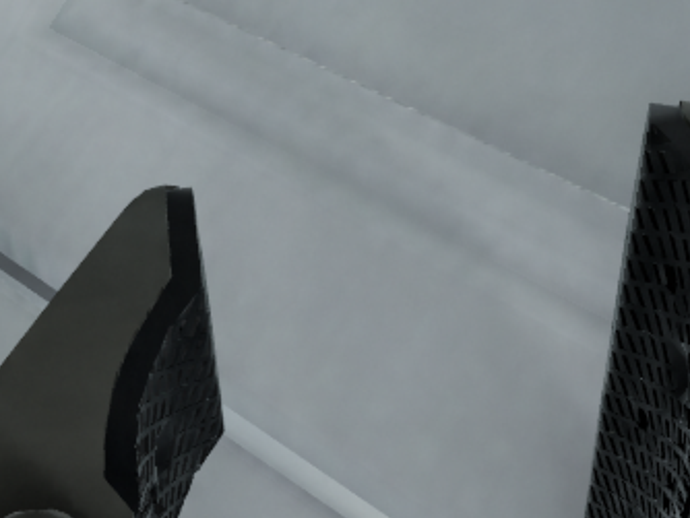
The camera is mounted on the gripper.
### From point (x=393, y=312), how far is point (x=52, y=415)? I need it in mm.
Straight line: 75 mm.

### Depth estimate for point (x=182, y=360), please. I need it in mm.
Roughly 115 mm from the viewpoint.

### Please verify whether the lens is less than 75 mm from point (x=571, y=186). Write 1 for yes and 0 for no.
0

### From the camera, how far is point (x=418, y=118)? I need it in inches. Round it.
I'd say 7 in.

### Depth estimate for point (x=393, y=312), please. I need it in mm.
Point (x=393, y=312) sits about 174 mm away.

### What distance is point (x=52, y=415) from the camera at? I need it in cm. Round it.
The camera is 10 cm from point (x=52, y=415).

